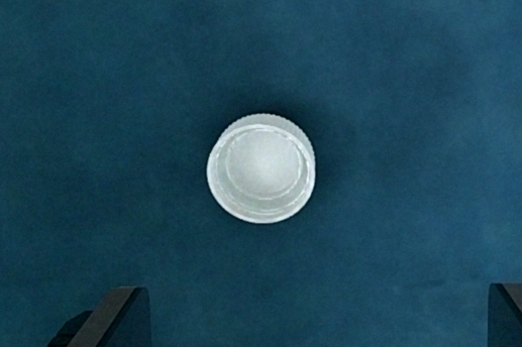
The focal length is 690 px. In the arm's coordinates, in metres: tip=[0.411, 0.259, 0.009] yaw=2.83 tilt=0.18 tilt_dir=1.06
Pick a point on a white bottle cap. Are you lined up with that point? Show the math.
White bottle cap: at (263, 150)
Going straight down, the gripper lands at: (325, 202)
Gap right in the picture ≈ -0.017 m
Gap up in the picture ≈ 0.018 m
Picture right, in the arm's axes = (cos(yaw), sin(yaw)) = (cos(2.83), sin(2.83)) = (-0.952, 0.307)
Picture up, in the arm's axes = (-sin(yaw), cos(yaw)) = (-0.307, -0.952)
Move = gap right × picture right + gap up × picture up = -0.017 × (-0.952, 0.307) + 0.018 × (-0.307, -0.952) = (0.011, -0.022) m
Target = tip + move = (0.411, 0.259) + (0.011, -0.022) = (0.422, 0.237) m
Distance to move = √(0.011² + (-0.022)²) = 0.025 m
Lined up (within 0.02 m)? 0.025 ≥ 0.02, so no
